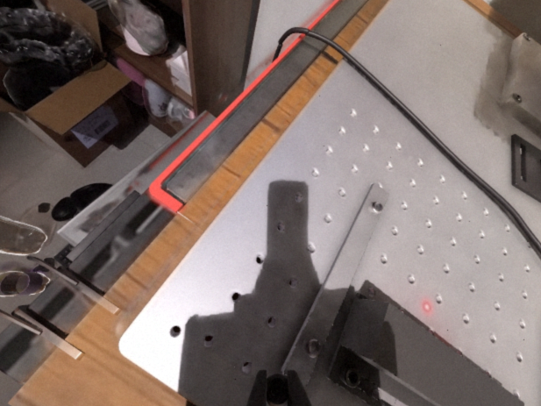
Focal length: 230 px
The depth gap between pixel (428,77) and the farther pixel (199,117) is 37.3 cm.
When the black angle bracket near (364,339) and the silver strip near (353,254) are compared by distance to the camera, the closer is the black angle bracket.
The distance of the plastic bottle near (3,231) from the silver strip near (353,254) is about 89.0 cm.
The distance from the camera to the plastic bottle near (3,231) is 59.5 cm.
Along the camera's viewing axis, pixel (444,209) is 19.3 cm out.
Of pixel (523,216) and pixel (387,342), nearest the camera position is pixel (387,342).
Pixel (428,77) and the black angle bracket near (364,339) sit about 27.4 cm from each other.
